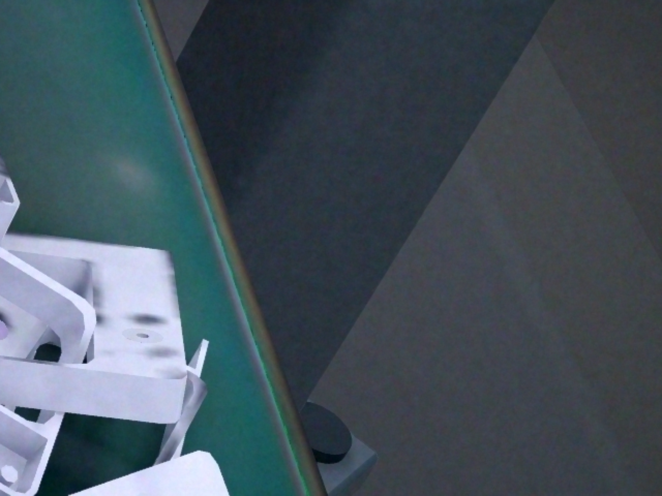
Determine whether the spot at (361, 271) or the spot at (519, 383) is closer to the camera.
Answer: spot at (361, 271)
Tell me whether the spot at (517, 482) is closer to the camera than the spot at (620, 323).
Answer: yes
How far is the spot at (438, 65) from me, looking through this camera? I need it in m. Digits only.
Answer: 1.06
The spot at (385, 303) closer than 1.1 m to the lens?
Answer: no
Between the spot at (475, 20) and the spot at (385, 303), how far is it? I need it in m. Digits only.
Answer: 1.21
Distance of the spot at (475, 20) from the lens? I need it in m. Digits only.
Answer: 1.05
